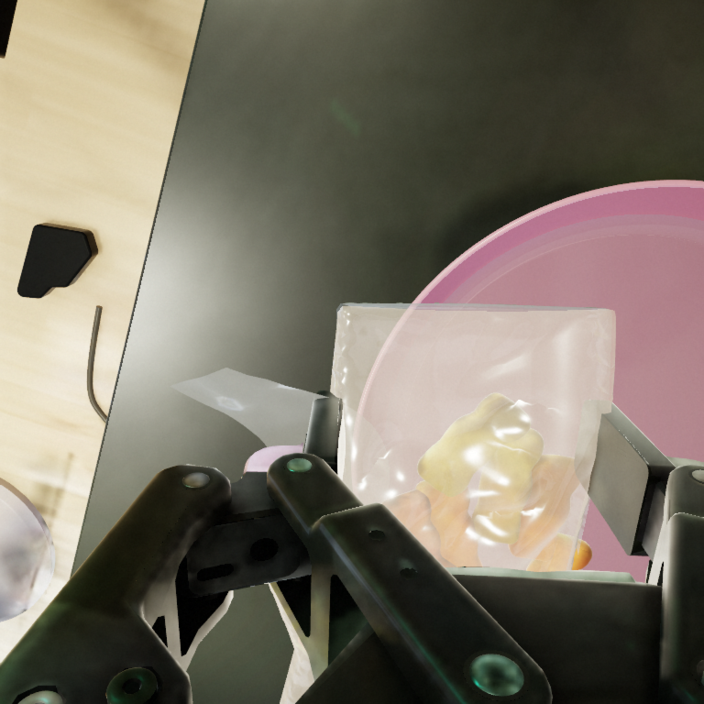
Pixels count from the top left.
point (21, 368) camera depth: 103 centimeters
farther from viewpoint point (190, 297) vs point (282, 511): point (190, 297)
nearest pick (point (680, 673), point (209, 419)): point (680, 673)
